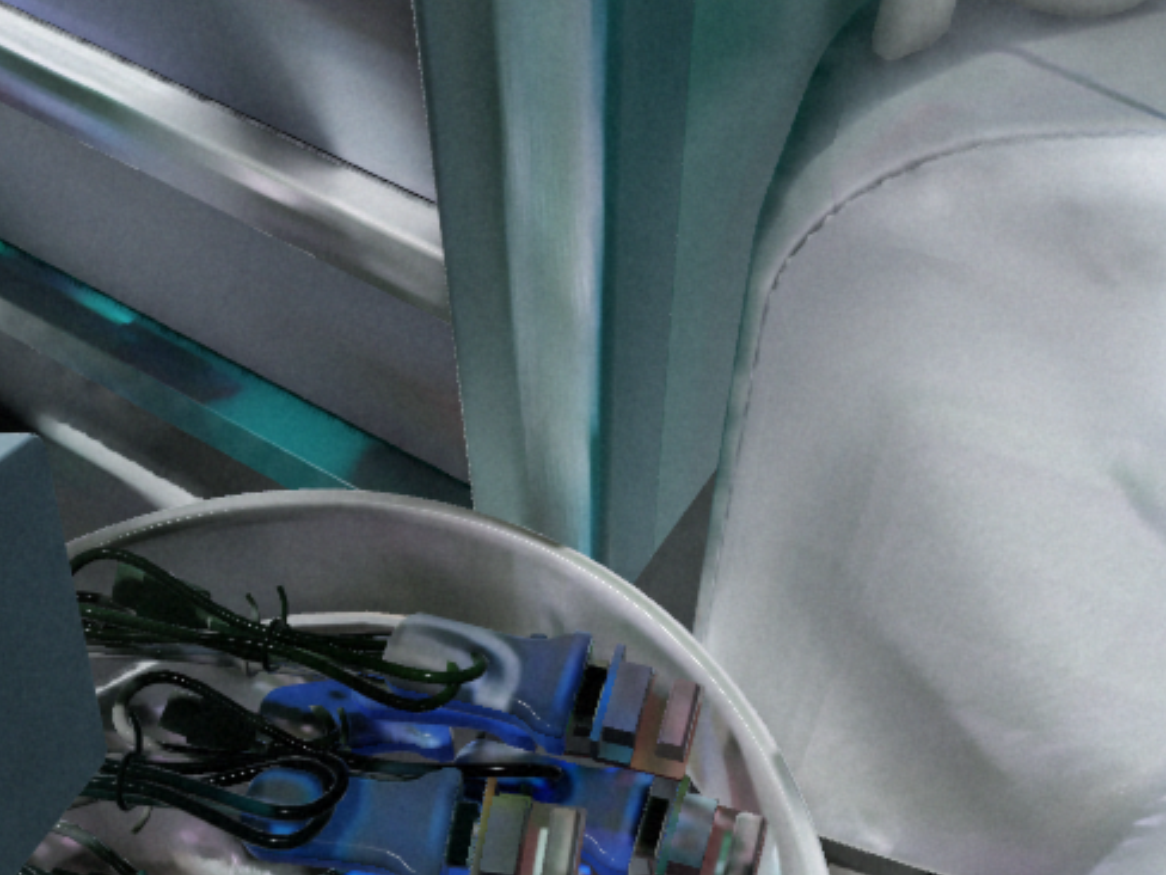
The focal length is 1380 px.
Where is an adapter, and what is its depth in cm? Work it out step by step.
Position in the image: (555, 672)
Opposite edges: (112, 594), (697, 720)
Span in pixels = √((697 - 112)² + (720 - 594)²) = 598 px
Actual span ≈ 17.7 cm
Depth = focal length × actual span / span in pixels = 1380 × 17.7 / 598 = 40.8 cm
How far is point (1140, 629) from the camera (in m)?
0.449
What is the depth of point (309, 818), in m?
0.349
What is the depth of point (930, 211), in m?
0.383
